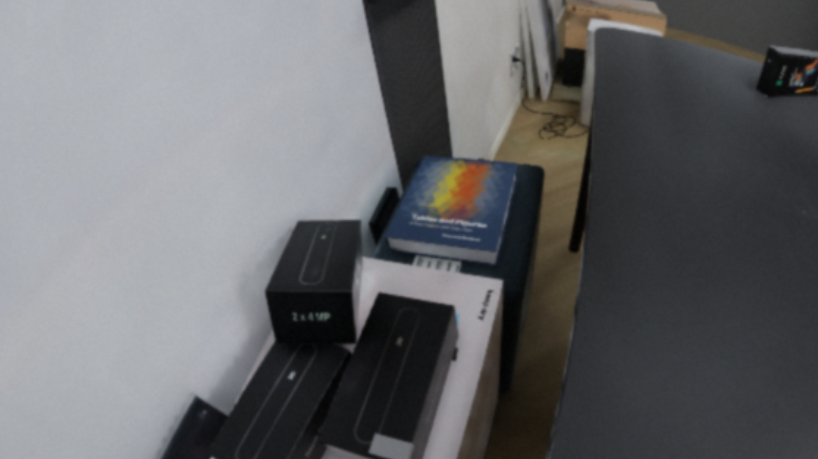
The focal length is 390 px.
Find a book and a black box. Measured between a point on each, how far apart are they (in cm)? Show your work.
Book: at (448, 188), depth ≈ 76.0 cm
Black box: at (804, 81), depth ≈ 50.9 cm
Offset across the image ≈ 75.7 cm
Depth offset = 76.0 - 50.9 = 25.1 cm
Straight-line distance = √(offset across the image² + depth offset²) = √(75.7² + 25.1²) = 79.8 cm
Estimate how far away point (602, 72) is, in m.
0.576
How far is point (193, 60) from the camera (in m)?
0.331
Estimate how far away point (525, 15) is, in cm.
164.5
